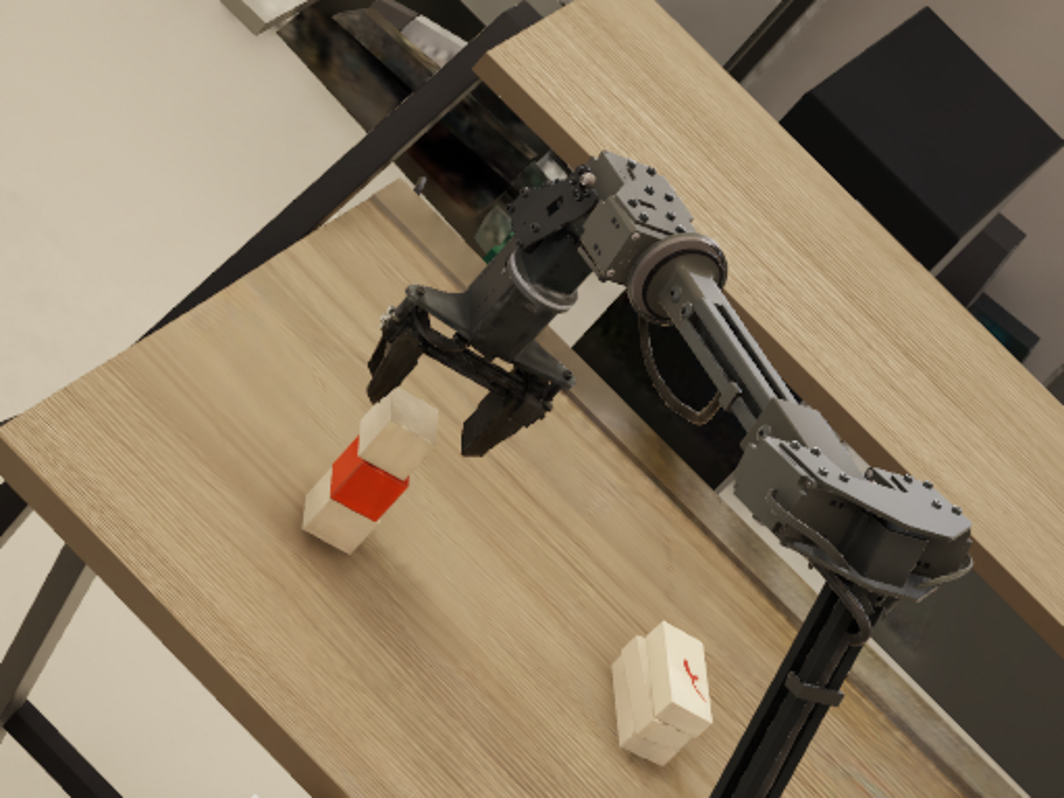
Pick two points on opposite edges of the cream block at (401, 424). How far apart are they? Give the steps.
Physical span ≈ 4.2 cm
Opposite edges: (379, 467), (417, 397)
Apparent span = √((417 - 379)² + (467 - 397)²) = 80 px
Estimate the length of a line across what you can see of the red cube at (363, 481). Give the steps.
Physical span ≈ 3.9 cm
Opposite edges: (336, 459), (390, 504)
Apparent span = √((390 - 336)² + (504 - 459)²) = 70 px
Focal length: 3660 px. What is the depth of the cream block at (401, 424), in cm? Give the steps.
Distance = focal length × physical span / apparent span = 3660 × 4.2 / 80 = 192.2 cm
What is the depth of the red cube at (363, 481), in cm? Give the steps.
Distance = focal length × physical span / apparent span = 3660 × 3.9 / 70 = 203.9 cm
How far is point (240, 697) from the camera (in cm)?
181.1
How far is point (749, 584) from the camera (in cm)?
214.5
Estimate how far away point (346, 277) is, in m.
2.10
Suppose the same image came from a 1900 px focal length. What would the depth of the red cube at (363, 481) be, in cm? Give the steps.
Distance = focal length × physical span / apparent span = 1900 × 3.9 / 70 = 105.9 cm
